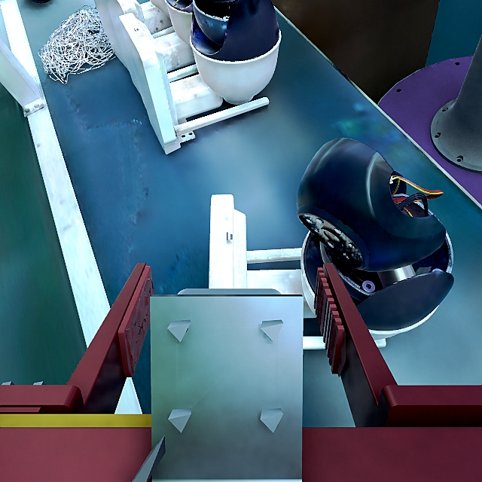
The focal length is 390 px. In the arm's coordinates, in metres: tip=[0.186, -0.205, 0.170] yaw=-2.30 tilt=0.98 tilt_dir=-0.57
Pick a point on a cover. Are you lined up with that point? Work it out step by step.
Cover: at (364, 211)
Where the gripper would land if lowered straight down: (294, 379)
Offset right in the image ~ 0.064 m
Offset up in the image ~ 0.056 m
Image right, in the arm's axes = (cos(yaw), sin(yaw)) = (cos(-2.30), sin(-2.30)) = (-0.666, -0.746)
Image up, in the arm's axes = (-sin(yaw), cos(yaw)) = (0.746, -0.666)
Move = offset right * image right + offset up * image up = 0.064 * (-0.666, -0.746) + 0.056 * (0.746, -0.666) = (-0.001, -0.085) m
Target = tip + move = (0.186, -0.205) + (-0.001, -0.085) = (0.185, -0.290) m
Distance to move = sqrt((-0.001)**2 + (-0.085)**2) = 0.085 m
Lined up (within 0.02 m)? 0.085 >= 0.02, so no
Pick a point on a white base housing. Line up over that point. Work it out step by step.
White base housing: at (231, 58)
Where the gripper would land if lowered straight down: (294, 379)
Offset right in the image ~ -0.045 m
Offset up in the image ~ 0.363 m
Image right, in the arm's axes = (cos(yaw), sin(yaw)) = (cos(-2.30), sin(-2.30)) = (-0.666, -0.746)
Image up, in the arm's axes = (-sin(yaw), cos(yaw)) = (0.746, -0.666)
Move = offset right * image right + offset up * image up = -0.045 * (-0.666, -0.746) + 0.363 * (0.746, -0.666) = (0.301, -0.208) m
Target = tip + move = (0.186, -0.205) + (0.301, -0.208) = (0.487, -0.413) m
Distance to move = sqrt(0.301**2 + (-0.208)**2) = 0.366 m
Lined up before moving (within 0.02 m)? 0.366 >= 0.02, so no
